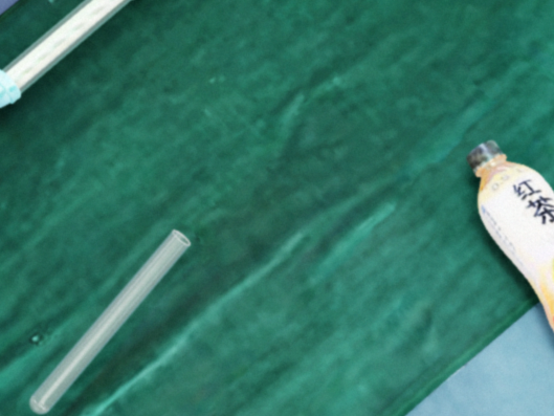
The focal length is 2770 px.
- depth reading for the toy water pump near 19,80: 2.39 m
- the glass tube near 142,279 range from camera: 2.34 m
- the glass tube near 142,279–the toy water pump near 19,80 distance: 0.21 m
- measured depth of point 4,89: 2.38 m
- real distance point 10,80 to point 483,178: 0.41 m
